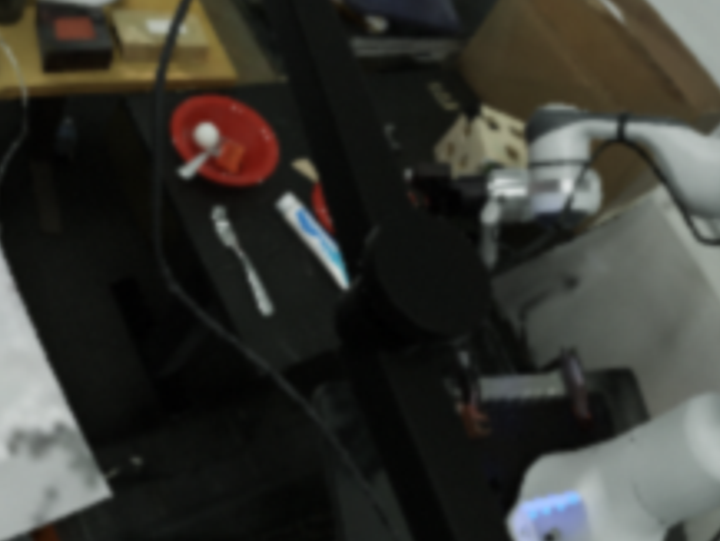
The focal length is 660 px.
The red bowl at (x=197, y=111) is at a depth of 1.0 m.
From the lens, the point at (x=625, y=187) is about 1.3 m away.
Of the point at (x=632, y=54) and the point at (x=54, y=197), the more remote from the camera is the point at (x=54, y=197).
Between the point at (x=141, y=124) and the point at (x=396, y=14), the object deeper in the scene is the point at (x=396, y=14).
The z-distance from the camera to the point at (x=187, y=522) is 1.4 m.
From where the picture was taken, the point at (x=442, y=353) is about 2.1 m away.
